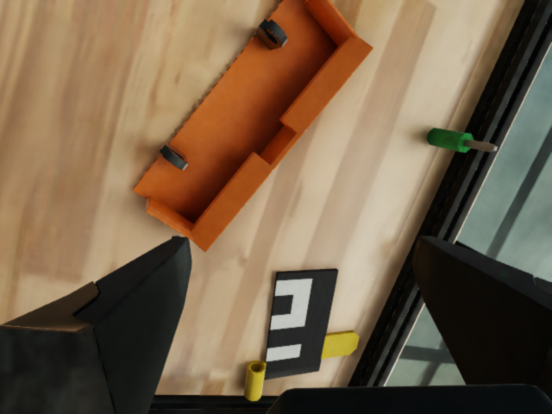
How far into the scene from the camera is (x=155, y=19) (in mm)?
186

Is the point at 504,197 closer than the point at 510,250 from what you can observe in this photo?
Yes

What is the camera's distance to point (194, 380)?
0.890ft

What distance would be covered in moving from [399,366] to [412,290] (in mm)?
1529

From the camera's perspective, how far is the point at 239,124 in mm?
214

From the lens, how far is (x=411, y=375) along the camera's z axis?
5.374ft

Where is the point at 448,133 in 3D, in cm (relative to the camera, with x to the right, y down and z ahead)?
(12.2, -5.2, 24.7)

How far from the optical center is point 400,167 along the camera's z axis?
0.27m

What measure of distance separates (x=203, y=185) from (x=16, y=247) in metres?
0.11

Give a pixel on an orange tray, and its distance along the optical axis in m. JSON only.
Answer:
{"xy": [291, 62], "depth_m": 0.212}

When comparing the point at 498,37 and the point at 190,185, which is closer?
the point at 190,185

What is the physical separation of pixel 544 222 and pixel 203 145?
186.3 cm

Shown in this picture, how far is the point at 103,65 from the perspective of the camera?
0.18m

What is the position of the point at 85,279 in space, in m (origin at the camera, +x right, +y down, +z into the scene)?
(-0.120, 0.046, 0.220)

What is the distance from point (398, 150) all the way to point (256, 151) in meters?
0.11

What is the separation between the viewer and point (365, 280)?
0.29 metres

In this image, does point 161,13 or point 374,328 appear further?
point 374,328

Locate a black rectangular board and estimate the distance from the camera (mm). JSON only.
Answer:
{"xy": [307, 318], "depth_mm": 280}

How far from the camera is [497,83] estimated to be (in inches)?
10.26
